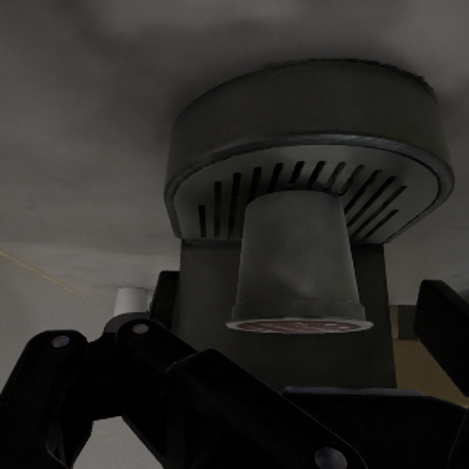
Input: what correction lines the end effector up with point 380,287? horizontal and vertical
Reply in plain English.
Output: Shift 5.0 cm right and 1.9 cm down.
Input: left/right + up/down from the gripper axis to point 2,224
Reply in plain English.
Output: Go 17.8 cm left and 1.7 cm down.
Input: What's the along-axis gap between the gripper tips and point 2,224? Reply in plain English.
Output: 13.0 cm more.
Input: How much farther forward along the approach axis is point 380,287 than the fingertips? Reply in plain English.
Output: Around 3.6 cm forward.
